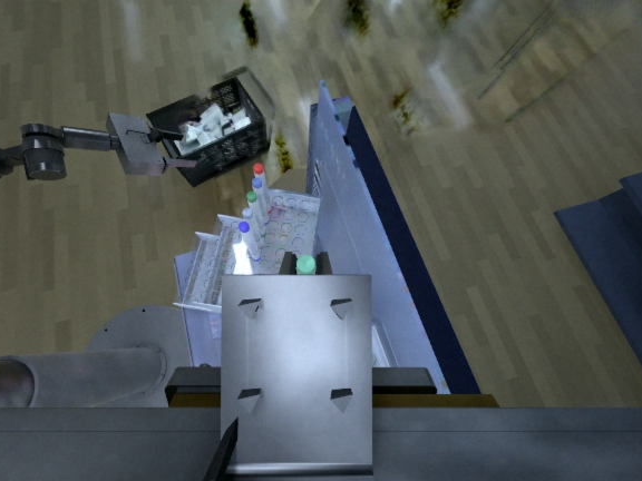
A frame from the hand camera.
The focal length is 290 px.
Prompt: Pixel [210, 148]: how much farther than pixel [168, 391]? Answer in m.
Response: about 1.456 m

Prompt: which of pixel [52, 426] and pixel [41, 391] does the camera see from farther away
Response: pixel [41, 391]

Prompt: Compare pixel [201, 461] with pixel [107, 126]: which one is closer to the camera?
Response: pixel [201, 461]

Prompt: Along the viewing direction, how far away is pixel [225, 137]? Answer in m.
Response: about 1.518 m

